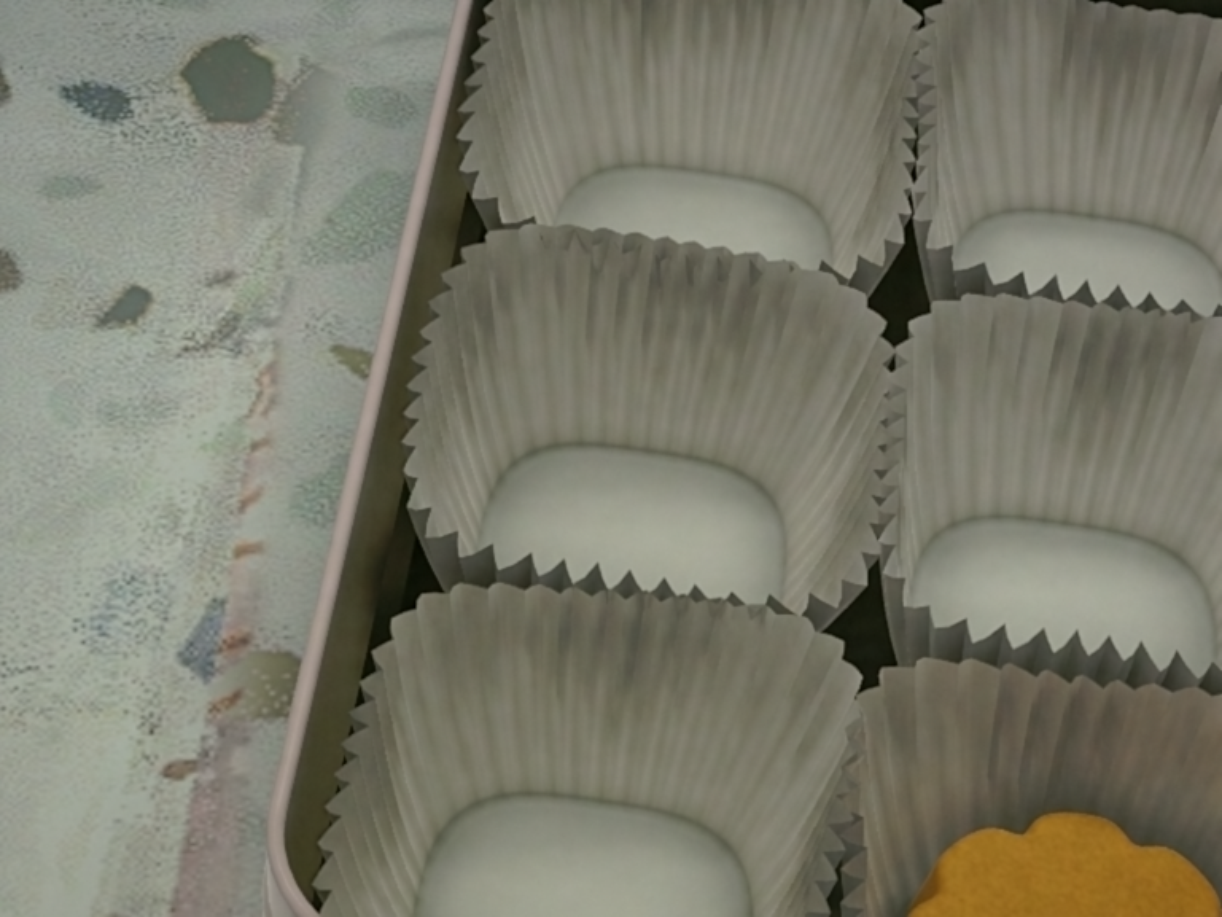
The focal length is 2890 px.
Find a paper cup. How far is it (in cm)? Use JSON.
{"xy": [731, 406], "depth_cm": 38.7}
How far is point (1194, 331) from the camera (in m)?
0.371
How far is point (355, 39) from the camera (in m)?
0.445
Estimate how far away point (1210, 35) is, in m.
0.406
